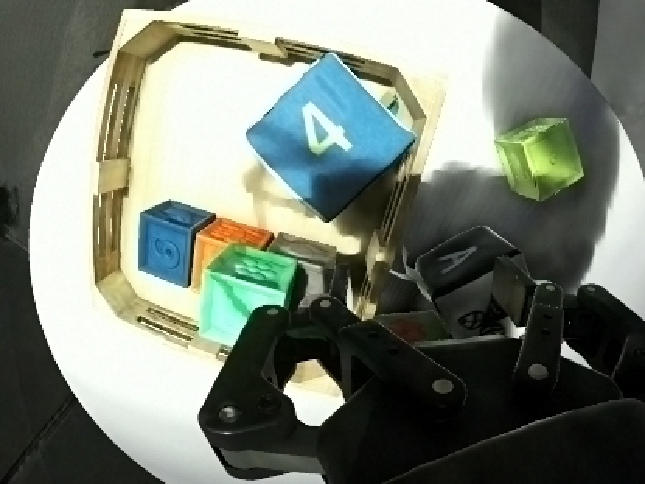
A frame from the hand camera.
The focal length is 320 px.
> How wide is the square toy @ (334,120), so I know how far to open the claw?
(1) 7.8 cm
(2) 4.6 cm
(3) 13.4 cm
(1) 7.8 cm
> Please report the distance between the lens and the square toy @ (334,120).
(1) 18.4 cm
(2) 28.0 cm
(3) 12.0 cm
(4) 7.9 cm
(1) 18.4 cm
